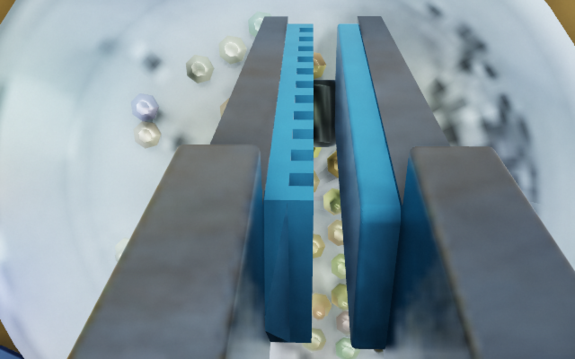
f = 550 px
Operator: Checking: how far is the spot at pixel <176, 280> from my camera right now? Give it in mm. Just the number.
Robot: 27
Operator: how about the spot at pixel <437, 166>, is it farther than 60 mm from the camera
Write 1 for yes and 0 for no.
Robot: 0
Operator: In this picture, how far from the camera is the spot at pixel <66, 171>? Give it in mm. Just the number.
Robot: 111
